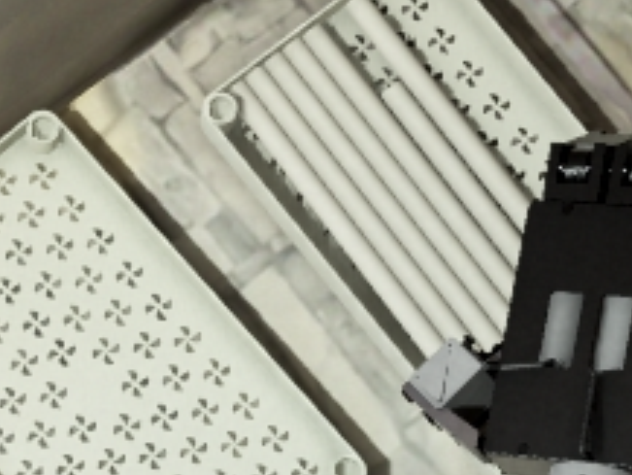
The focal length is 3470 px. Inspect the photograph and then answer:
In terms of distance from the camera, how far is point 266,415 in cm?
182.8

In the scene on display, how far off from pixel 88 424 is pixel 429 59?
0.893 feet

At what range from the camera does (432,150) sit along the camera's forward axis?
6.095 ft

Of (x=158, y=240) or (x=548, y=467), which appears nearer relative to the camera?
(x=548, y=467)

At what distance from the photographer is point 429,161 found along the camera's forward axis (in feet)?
6.130

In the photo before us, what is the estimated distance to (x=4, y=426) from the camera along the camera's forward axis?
1813mm

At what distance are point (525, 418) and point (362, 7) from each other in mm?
304

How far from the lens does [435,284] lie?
184.3 centimetres

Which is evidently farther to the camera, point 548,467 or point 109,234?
point 109,234

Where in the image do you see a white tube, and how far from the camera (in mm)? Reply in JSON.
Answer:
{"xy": [257, 115], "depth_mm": 1852}

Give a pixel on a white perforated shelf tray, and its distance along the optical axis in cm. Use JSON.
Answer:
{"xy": [193, 313], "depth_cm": 183.7}

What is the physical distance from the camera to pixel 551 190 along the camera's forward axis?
1.703 m

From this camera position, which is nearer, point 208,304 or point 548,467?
point 548,467

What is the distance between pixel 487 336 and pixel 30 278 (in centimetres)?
24.3

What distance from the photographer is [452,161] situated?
1.856 meters

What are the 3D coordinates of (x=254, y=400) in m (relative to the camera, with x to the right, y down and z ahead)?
(-0.032, 0.086, 1.831)

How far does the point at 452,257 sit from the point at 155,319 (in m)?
0.161

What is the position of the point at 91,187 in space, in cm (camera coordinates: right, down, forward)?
(-11.9, -2.6, 184.8)

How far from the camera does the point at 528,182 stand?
1.871m
